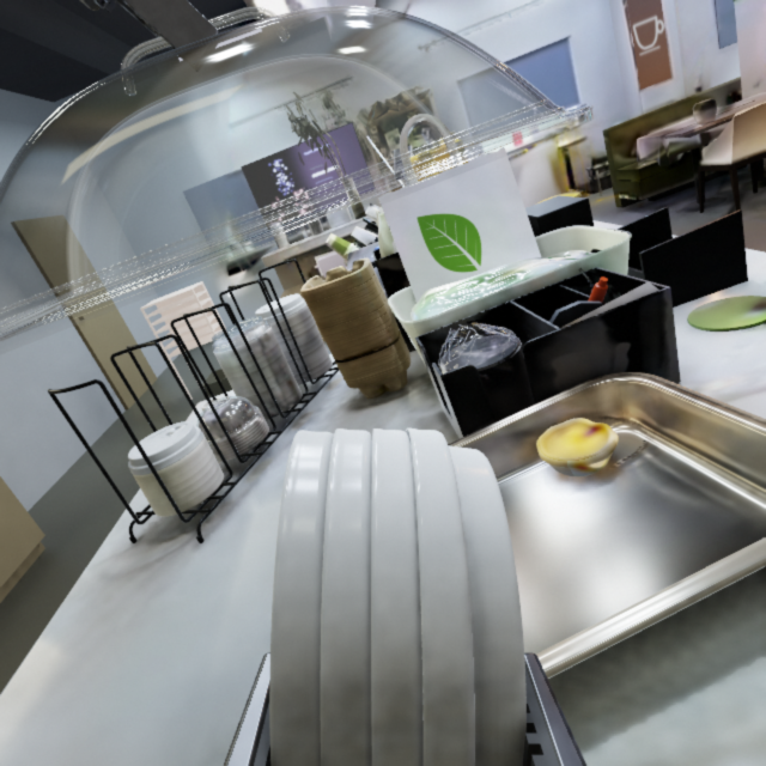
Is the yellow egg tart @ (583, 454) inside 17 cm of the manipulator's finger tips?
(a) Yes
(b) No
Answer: (b) No
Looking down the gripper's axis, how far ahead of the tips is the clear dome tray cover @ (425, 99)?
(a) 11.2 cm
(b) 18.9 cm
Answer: (b) 18.9 cm
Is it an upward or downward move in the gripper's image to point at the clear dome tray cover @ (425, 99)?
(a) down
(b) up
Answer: (b) up
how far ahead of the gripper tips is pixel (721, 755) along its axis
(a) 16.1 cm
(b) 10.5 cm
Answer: (b) 10.5 cm
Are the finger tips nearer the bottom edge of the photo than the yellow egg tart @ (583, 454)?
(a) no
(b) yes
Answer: (b) yes
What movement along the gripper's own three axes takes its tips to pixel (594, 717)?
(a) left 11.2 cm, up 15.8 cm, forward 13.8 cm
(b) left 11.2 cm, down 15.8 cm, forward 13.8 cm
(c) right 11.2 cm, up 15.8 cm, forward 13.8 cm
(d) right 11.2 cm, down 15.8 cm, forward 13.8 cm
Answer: (d) right 11.2 cm, down 15.8 cm, forward 13.8 cm
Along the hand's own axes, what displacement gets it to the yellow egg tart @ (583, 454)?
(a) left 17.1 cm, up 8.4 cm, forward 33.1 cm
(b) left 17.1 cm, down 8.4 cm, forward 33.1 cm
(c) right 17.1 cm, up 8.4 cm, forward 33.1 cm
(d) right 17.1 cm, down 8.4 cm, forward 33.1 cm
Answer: (d) right 17.1 cm, down 8.4 cm, forward 33.1 cm
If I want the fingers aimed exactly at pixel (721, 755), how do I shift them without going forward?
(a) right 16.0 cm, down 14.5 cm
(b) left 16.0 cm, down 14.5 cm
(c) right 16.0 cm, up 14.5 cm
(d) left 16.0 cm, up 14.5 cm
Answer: (a) right 16.0 cm, down 14.5 cm
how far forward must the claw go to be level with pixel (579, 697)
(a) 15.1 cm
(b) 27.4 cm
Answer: (a) 15.1 cm
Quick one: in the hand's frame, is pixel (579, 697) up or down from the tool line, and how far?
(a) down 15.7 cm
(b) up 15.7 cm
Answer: (a) down 15.7 cm
